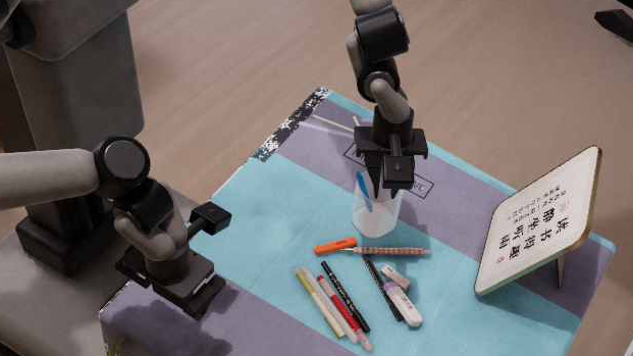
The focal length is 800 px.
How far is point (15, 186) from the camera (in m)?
0.842
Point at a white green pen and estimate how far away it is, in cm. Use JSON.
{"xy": [327, 315], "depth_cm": 121.2}
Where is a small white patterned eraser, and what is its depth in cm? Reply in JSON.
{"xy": [403, 282], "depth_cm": 126.6}
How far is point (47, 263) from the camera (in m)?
1.604
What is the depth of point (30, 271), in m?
1.605
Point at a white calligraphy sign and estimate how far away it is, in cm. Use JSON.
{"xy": [542, 227], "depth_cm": 120.7}
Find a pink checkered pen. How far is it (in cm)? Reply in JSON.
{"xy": [414, 250], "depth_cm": 130.6}
